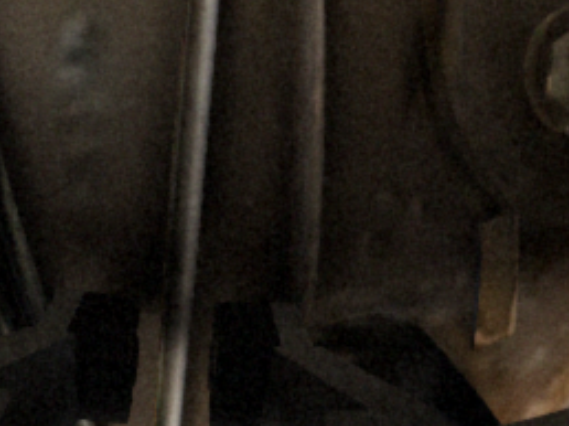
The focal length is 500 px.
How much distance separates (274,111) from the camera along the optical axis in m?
0.094

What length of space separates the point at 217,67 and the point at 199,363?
6.5 cm

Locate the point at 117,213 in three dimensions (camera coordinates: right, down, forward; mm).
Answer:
(-33, 1, 95)

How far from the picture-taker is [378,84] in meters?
0.096

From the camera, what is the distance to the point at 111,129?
0.293 ft

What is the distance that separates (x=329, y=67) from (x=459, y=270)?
57 mm

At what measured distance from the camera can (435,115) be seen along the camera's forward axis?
0.100 metres

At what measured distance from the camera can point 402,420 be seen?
0.188 ft

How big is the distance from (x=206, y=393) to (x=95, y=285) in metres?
0.037

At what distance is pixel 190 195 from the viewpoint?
86 mm

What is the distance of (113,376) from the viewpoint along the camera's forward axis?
0.072 m

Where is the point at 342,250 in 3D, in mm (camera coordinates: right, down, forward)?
(12, 8, 106)

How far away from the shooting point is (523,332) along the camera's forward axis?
4.89 inches

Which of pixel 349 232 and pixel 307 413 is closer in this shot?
pixel 307 413

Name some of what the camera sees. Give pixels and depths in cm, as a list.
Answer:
- steel plate (554,71): 8.4 cm

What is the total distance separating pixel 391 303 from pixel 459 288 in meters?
0.018

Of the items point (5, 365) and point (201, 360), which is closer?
point (5, 365)

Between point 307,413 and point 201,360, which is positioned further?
point 201,360
